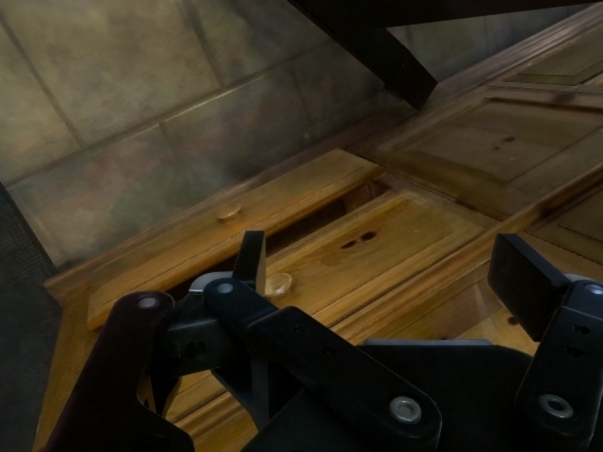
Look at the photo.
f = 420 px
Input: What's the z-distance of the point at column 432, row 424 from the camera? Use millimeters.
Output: 67 mm.
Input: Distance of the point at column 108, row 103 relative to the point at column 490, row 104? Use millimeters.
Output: 794 mm.
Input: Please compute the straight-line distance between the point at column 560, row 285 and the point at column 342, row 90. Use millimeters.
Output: 950 mm.
